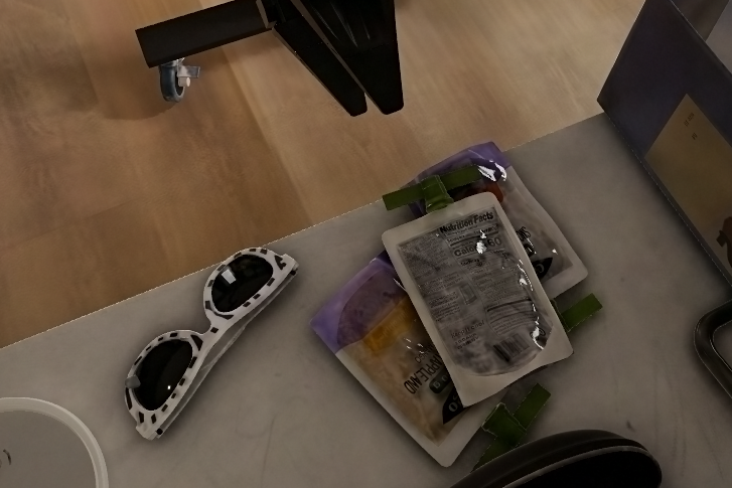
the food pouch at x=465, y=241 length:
13.0 cm
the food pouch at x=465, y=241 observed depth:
38.7 cm
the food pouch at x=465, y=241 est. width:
7.7 cm
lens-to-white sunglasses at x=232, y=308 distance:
37.0 cm
